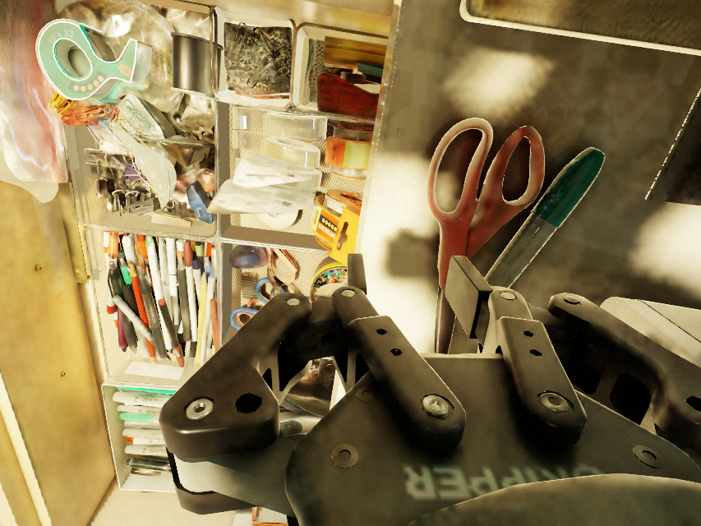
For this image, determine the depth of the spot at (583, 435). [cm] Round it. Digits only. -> 8
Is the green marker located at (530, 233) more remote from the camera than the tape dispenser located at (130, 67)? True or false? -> False.
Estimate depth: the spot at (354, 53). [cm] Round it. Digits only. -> 33
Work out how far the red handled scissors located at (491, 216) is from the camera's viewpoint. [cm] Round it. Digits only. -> 24
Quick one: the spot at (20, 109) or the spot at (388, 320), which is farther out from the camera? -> spot at (20, 109)
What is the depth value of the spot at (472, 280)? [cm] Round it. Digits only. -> 14
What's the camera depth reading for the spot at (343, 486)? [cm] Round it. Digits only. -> 6
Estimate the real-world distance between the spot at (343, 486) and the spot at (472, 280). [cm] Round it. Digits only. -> 10
